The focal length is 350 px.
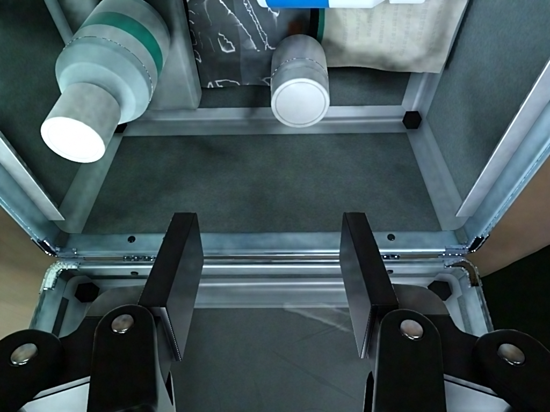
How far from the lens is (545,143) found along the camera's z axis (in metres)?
0.143

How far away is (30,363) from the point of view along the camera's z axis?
2.65 inches

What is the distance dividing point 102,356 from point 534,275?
496mm

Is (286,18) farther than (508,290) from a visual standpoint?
No

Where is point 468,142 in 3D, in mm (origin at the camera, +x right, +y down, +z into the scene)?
(110, -36, 202)

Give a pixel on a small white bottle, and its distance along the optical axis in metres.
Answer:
(294, 73), 0.187 metres

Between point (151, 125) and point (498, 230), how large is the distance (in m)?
0.378

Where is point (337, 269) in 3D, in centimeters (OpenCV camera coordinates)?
(3.7, 3.8, 21.1)

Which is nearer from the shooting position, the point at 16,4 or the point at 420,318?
the point at 420,318

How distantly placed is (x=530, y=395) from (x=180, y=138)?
25.5 centimetres

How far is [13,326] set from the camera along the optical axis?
62.3cm

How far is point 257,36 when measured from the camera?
214 mm

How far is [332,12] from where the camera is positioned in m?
0.202

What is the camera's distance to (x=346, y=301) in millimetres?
229

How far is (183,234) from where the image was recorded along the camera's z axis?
0.334 ft

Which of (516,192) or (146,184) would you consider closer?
(516,192)

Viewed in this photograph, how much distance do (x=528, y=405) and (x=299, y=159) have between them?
8.11 inches

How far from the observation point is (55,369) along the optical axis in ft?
0.229
